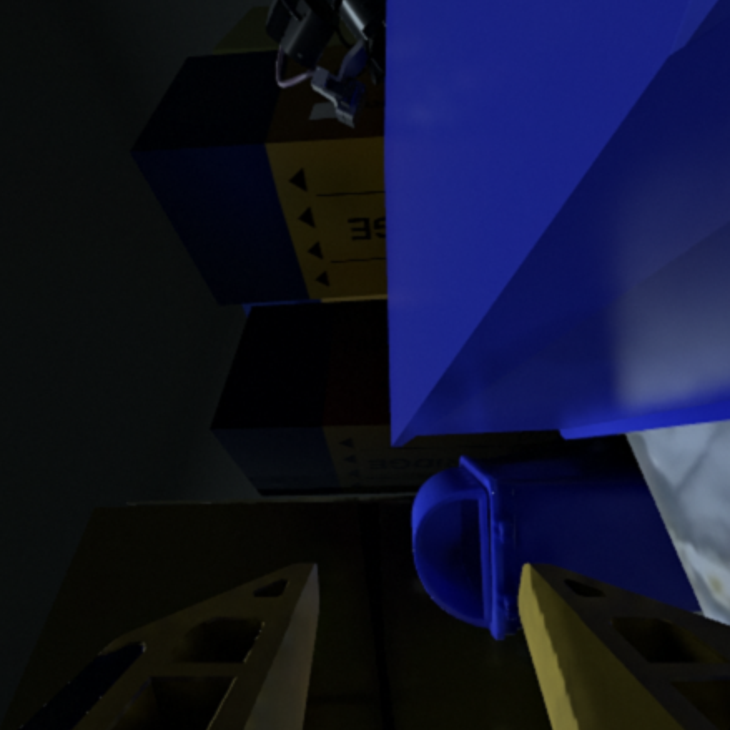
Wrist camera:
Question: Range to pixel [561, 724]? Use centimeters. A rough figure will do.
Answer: 7 centimeters

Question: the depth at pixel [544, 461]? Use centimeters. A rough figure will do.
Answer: 124 centimeters

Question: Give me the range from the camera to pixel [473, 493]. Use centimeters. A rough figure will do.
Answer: 107 centimeters

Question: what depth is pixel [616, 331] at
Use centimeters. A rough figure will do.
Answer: 8 centimeters

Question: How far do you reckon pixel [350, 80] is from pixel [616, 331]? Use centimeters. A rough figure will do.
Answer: 49 centimeters

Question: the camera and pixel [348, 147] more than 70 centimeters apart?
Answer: Yes

